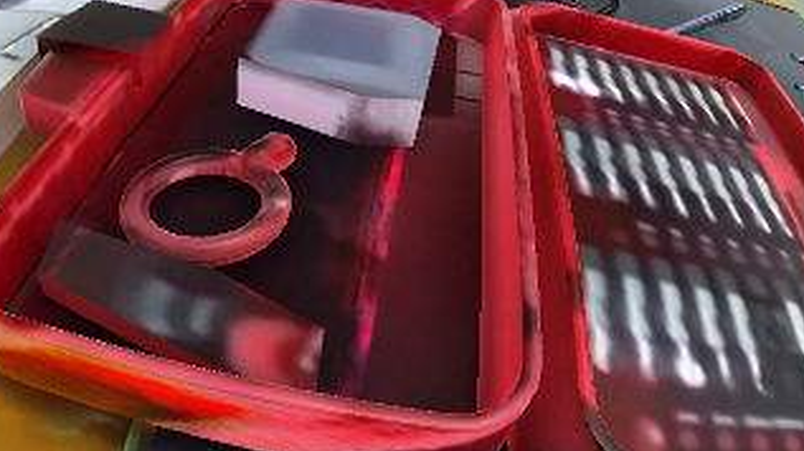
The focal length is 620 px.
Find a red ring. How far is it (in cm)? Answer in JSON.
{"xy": [221, 249], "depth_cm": 11.4}
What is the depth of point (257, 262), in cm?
11.9
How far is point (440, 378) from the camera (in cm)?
10.0
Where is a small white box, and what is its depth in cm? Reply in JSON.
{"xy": [308, 59], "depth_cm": 15.4}
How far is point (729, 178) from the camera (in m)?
0.142
